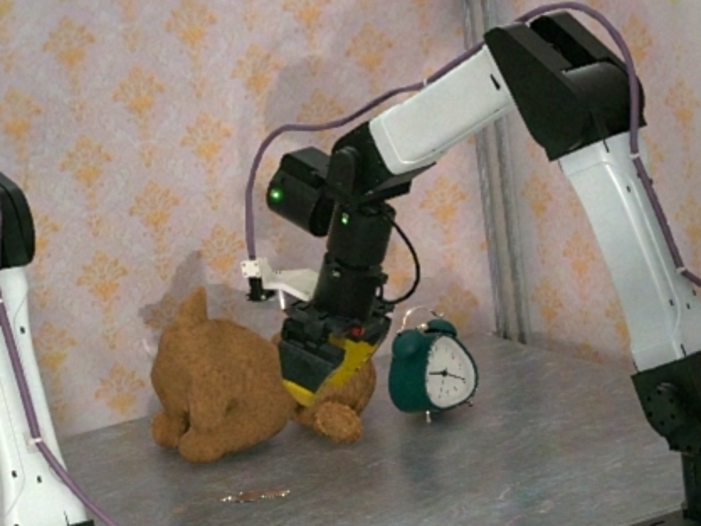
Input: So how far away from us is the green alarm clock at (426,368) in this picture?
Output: Approximately 2.60 m.
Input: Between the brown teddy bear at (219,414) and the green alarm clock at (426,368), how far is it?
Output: 0.22 m
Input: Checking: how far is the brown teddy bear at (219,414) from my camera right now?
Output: Depth: 2.55 m.
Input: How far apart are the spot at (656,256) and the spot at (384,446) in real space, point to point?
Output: ~0.49 m
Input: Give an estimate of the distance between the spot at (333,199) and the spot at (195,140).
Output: Close to 0.46 m.
